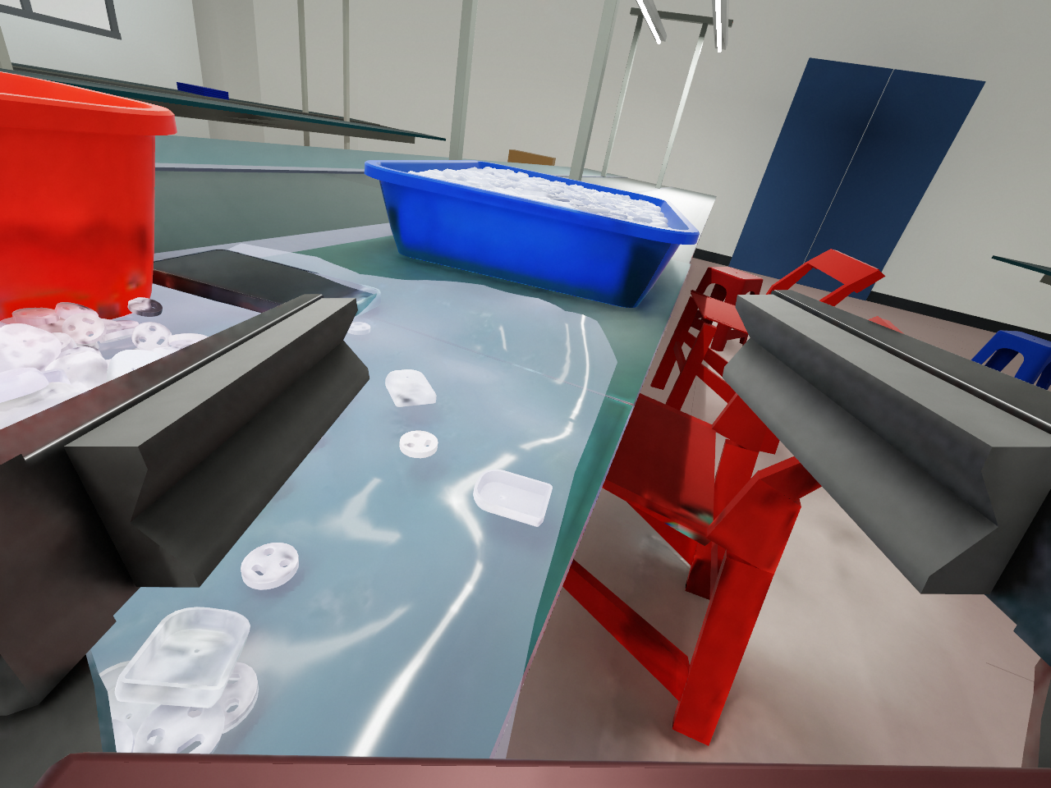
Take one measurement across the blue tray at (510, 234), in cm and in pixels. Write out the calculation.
True size ≈ 32.2 cm
Opposite edges: (382, 195), (670, 259)
Size in pixels = √((670 − 382)² + (259 − 195)²) = 295 px
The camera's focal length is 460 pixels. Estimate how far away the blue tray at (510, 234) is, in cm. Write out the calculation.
Distance = focal length × true size ÷ size in pixels = 460 × 32.2 ÷ 295 = 50.2 cm
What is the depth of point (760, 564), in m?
0.710
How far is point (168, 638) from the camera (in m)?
0.131
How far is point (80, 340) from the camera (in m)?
0.249
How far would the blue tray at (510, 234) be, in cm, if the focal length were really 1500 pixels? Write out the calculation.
Distance = focal length × true size ÷ size in pixels = 1500 × 32.2 ÷ 295 = 163.7 cm
